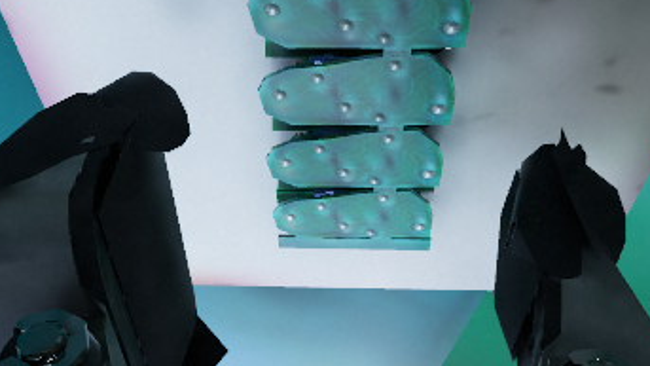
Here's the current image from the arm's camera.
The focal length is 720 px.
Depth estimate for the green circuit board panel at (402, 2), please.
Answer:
12.1 cm, roughly.
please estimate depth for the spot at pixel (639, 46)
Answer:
I'd estimate 13.9 cm.
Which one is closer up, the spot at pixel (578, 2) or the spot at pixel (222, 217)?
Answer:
The spot at pixel (578, 2), I think.
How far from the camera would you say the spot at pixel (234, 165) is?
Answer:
17.4 cm from the camera.
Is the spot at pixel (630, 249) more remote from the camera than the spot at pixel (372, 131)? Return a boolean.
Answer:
true
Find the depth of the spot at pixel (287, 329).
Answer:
The depth is 24.8 cm.
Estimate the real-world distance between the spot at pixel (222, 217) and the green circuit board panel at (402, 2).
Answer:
The distance is about 9.1 cm.
